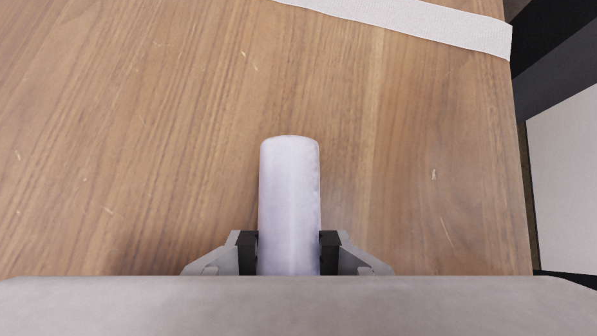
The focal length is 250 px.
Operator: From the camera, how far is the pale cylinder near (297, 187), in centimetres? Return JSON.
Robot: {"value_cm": 12.8}
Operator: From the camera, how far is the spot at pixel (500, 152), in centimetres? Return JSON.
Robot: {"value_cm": 19.1}
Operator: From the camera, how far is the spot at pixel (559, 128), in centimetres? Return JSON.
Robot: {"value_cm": 98.8}
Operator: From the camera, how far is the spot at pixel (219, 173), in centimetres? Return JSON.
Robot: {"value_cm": 17.6}
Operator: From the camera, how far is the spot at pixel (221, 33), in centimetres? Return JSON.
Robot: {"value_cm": 21.3}
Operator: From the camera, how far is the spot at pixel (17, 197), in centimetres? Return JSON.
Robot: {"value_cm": 16.4}
